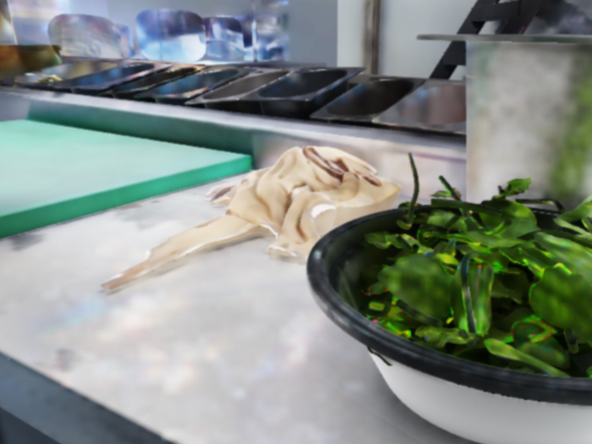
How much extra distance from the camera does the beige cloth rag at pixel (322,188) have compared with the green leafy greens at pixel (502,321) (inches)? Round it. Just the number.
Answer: 10
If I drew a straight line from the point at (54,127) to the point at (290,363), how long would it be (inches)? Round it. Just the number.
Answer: 27
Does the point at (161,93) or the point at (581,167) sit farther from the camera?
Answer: point at (161,93)
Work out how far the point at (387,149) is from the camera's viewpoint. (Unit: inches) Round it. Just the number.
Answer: 20
